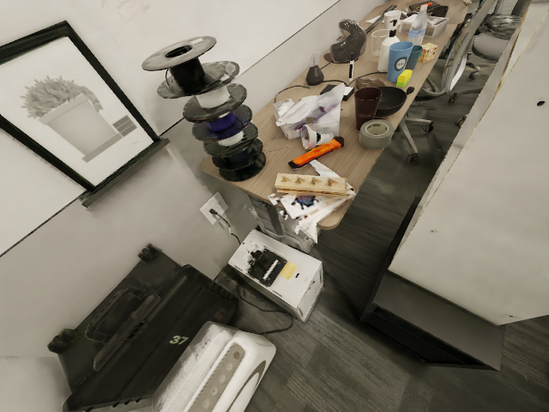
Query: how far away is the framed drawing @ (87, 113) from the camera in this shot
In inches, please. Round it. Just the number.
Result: 22
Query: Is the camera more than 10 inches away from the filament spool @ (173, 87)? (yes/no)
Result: yes
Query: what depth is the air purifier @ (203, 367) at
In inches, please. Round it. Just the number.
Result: 28
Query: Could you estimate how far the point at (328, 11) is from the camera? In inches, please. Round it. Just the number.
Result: 49
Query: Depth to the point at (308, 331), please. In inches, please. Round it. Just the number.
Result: 43
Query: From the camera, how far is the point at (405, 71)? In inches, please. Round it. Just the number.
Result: 37
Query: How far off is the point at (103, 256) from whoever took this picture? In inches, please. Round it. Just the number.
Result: 30
